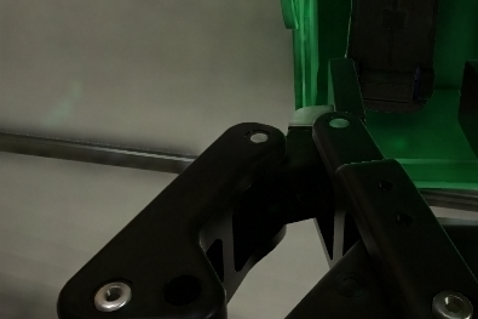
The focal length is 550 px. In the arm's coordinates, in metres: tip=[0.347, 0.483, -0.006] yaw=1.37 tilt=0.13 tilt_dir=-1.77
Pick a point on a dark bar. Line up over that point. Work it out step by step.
Dark bar: pixel (132, 158)
Going straight down, the gripper lands at: (403, 47)
Offset right in the image ≈ -0.120 m
Offset up in the image ≈ -0.072 m
Image right, in the arm's axes = (cos(yaw), sin(yaw)) = (cos(1.37), sin(1.37)) = (0.199, 0.980)
Image up, in the arm's axes = (-sin(yaw), cos(yaw)) = (-0.980, 0.199)
Move = offset right × image right + offset up × image up = -0.120 × (0.199, 0.980) + (-0.072) × (-0.980, 0.199) = (0.047, -0.132) m
Target = tip + move = (0.347, 0.483) + (0.047, -0.132) = (0.394, 0.351) m
Length of the move = √(0.047² + (-0.132)²) = 0.140 m
Lined up to begin with (within 0.02 m)? 0.140 ≥ 0.02, so no
